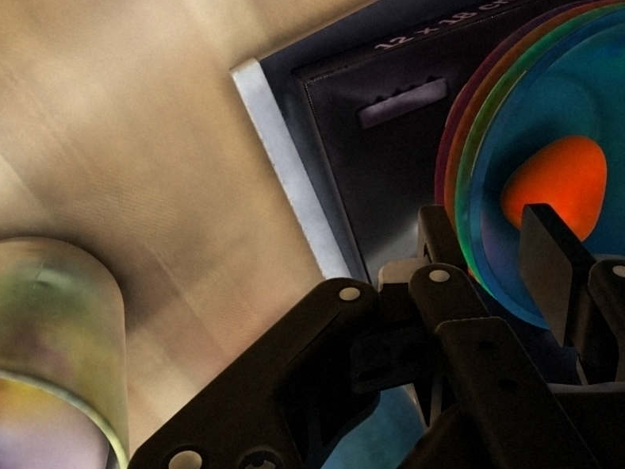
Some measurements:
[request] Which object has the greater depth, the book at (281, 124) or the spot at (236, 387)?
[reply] book at (281, 124)
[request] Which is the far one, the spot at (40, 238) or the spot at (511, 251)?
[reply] spot at (40, 238)
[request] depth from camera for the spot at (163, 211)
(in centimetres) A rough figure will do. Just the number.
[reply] 30
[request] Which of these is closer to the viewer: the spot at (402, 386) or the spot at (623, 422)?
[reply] spot at (623, 422)
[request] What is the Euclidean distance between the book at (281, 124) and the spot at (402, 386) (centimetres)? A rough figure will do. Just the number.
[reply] 16
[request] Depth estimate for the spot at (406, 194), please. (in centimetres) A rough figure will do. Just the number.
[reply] 28
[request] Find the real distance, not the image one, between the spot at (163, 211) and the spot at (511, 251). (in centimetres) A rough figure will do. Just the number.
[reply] 17
